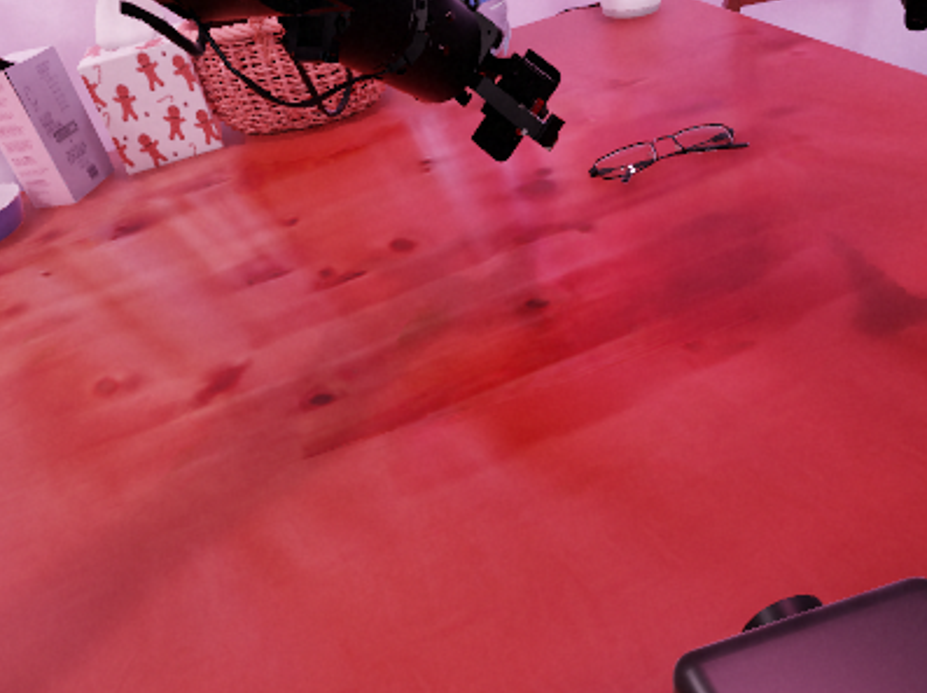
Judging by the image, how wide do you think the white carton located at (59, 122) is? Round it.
Approx. 10 cm.
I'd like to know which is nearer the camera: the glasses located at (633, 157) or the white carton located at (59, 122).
The glasses.
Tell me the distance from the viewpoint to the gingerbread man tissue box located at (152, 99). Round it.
Approx. 82 cm.
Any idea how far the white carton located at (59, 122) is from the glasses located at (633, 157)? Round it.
Approx. 61 cm.
